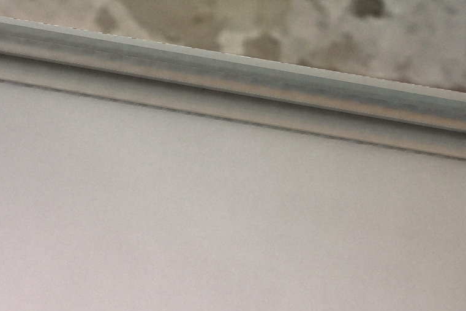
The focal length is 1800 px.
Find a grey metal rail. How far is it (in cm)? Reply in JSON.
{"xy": [419, 130], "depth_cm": 42.5}
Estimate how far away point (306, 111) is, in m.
0.425
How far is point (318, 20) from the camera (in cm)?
51.6
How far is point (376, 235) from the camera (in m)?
0.420
